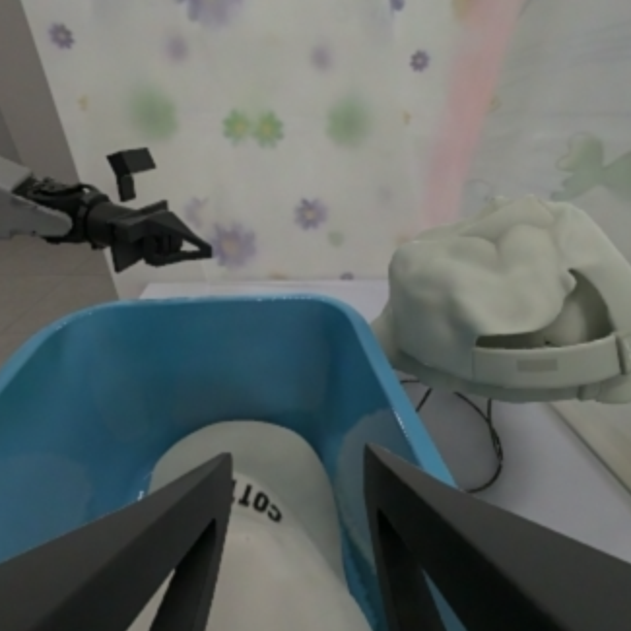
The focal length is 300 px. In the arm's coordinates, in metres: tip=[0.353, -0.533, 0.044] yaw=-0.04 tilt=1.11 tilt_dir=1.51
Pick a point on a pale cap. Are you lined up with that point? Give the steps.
Pale cap: pixel (519, 272)
Spot straight below the gripper: (291, 577)
Gap right in the picture ~ 0.122 m
Gap up in the picture ~ 0.105 m
Picture right, in the arm's axes = (cos(yaw), sin(yaw)) = (cos(-0.04), sin(-0.04)) = (0.999, -0.040)
Picture up, in the arm's axes = (-sin(yaw), cos(yaw)) = (0.040, 0.999)
Move = gap right * picture right + gap up * picture up = 0.122 * (0.999, -0.040) + 0.105 * (0.040, 0.999) = (0.126, 0.100) m
Target = tip + move = (0.353, -0.533) + (0.126, 0.100) = (0.479, -0.433) m
Distance to move = sqrt(0.126**2 + 0.100**2) = 0.161 m
Lined up (within 0.02 m)? 0.161 >= 0.02, so no
